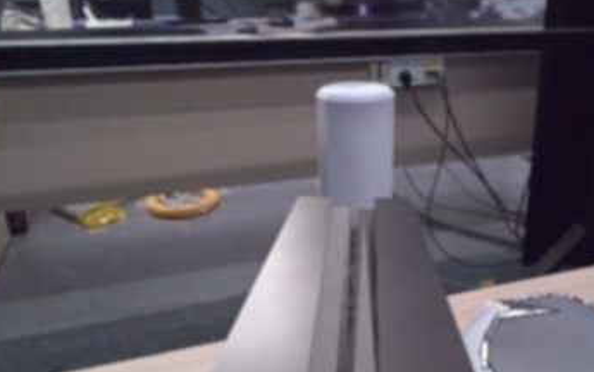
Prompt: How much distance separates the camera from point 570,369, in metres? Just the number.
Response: 0.343

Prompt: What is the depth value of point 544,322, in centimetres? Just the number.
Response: 34.1

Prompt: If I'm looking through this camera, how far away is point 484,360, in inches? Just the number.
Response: 10.5

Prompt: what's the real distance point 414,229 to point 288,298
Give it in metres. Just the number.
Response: 0.018

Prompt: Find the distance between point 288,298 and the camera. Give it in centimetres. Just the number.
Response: 4.8

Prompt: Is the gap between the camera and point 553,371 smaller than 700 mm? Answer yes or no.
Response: Yes.

